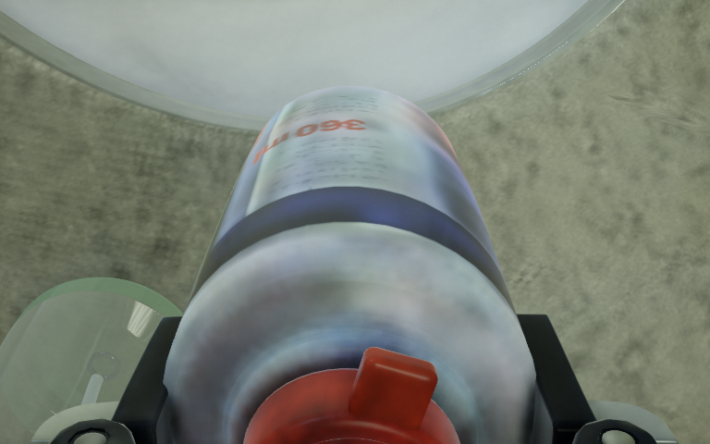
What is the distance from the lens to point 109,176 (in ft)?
0.965

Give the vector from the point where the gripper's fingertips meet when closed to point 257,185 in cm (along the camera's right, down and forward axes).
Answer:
(-2.0, -3.3, 0.2)

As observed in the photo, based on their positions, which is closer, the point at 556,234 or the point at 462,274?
the point at 462,274

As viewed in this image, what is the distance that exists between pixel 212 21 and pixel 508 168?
0.474ft

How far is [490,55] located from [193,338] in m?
0.221

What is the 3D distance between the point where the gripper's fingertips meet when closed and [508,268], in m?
0.161

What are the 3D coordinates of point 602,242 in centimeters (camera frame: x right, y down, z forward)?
(9.5, 0.8, 30.7)

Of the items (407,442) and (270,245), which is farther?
(270,245)

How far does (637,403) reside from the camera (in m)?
0.336

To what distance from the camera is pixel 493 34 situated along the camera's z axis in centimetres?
32.3

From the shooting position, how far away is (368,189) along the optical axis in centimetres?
14.6

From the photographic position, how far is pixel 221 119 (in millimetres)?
295

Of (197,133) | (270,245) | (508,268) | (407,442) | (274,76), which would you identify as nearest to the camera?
(407,442)

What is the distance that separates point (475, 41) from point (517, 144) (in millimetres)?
58

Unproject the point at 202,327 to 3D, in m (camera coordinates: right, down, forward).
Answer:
(-0.023, 0.016, 0.123)

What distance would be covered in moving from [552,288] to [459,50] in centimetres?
10.3

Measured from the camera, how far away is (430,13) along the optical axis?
1.142 feet

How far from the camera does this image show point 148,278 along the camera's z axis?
0.310 metres

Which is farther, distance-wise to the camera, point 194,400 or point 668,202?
point 668,202

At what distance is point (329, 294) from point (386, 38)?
0.243m

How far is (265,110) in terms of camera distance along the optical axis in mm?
314

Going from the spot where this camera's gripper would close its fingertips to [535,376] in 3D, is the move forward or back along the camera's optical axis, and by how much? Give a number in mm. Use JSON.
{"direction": "back", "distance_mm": 30}

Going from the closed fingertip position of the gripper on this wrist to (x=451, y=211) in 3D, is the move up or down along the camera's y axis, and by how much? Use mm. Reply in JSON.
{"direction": "up", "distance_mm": 27}

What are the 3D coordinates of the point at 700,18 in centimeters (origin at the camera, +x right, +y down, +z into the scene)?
(11.9, -7.0, 27.6)

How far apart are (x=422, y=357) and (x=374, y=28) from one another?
0.826 ft

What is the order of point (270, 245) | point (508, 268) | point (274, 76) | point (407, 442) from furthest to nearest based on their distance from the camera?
point (274, 76) → point (508, 268) → point (270, 245) → point (407, 442)

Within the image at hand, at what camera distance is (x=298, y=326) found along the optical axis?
0.394 ft
